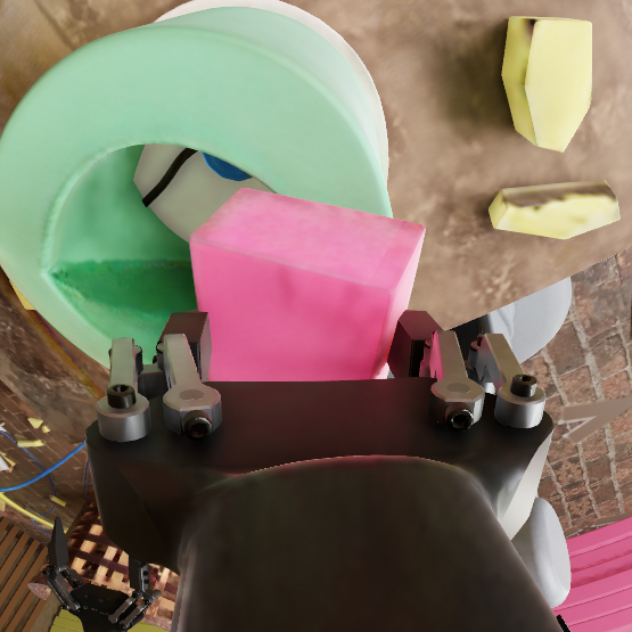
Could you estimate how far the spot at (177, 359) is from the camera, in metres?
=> 0.108 metres.
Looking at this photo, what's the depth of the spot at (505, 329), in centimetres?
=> 96.2 centimetres.
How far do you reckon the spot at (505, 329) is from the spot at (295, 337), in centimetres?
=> 89.2 centimetres.
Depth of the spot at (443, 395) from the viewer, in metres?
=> 0.094 metres.
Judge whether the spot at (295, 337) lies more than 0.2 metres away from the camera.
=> No.
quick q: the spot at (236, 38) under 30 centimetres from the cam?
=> Yes.
